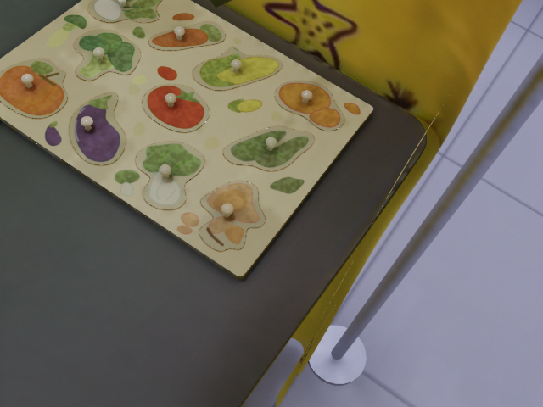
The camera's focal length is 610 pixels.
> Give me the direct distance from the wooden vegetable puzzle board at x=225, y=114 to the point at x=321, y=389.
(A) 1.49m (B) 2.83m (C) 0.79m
(C)
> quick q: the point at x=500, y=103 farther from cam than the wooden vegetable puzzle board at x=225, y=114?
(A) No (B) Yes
(B)
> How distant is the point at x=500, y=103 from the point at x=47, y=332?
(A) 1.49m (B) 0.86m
(A)
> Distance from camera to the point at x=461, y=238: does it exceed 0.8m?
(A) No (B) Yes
(B)
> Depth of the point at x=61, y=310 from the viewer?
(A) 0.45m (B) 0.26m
(A)
